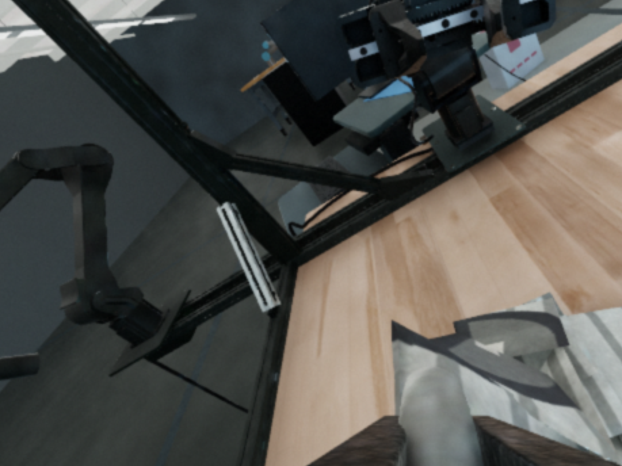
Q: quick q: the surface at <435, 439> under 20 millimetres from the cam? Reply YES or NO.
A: NO
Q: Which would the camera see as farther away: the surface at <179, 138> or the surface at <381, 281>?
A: The surface at <179, 138>
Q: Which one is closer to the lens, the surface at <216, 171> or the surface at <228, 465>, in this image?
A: The surface at <216, 171>
